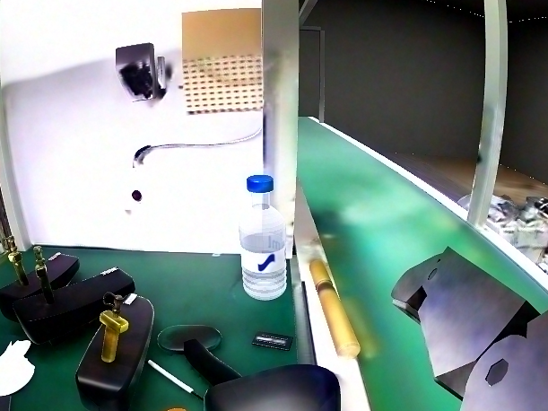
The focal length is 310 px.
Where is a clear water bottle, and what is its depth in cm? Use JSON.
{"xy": [271, 229], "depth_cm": 42.2}
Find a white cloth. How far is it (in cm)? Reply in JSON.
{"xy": [15, 371], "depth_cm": 29.2}
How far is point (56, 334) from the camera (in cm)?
33.9
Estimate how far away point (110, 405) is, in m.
0.24
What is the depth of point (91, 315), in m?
0.38
